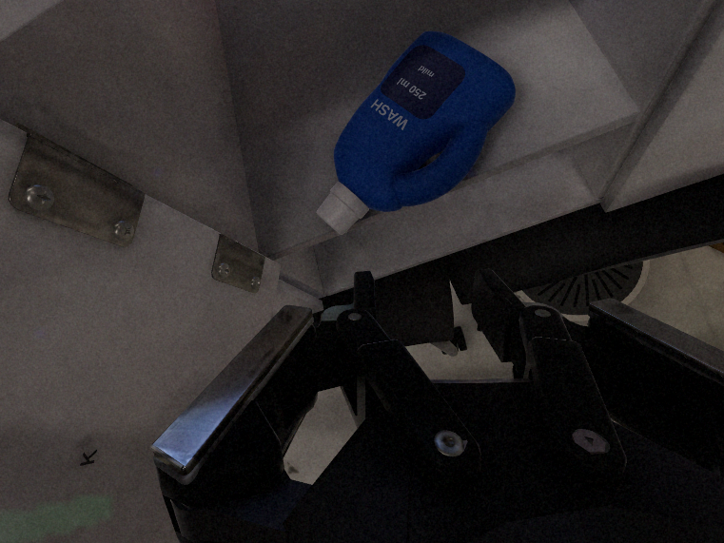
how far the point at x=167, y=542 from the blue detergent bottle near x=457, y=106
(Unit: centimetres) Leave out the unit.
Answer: 26.4
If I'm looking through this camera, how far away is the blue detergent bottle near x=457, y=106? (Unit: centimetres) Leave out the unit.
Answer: 21.1
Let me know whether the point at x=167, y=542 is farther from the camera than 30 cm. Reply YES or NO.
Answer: NO.
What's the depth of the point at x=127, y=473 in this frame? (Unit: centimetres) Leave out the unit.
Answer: 16.5
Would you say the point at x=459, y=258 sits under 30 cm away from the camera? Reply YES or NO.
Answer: NO.
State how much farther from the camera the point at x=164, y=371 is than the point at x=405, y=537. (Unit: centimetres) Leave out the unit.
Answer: 11.5
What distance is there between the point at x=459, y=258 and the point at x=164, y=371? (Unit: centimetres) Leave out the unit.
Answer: 31.4
